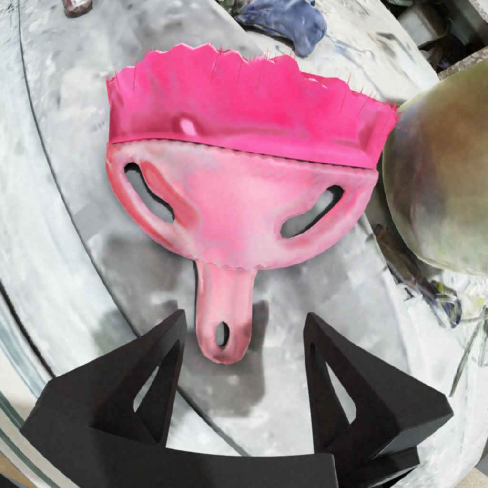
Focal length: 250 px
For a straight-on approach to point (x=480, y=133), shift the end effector 11.8cm to the right and 10.2cm up.
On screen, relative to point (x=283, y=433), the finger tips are higher.
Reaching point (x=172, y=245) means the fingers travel 4.2cm to the left, 2.4cm up and 3.4cm forward.
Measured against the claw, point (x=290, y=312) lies right.
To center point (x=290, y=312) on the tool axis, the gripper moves 2.9cm to the right and 2.4cm down.
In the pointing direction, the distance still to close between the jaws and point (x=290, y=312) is 3.5cm.
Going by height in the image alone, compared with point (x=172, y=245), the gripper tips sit lower.
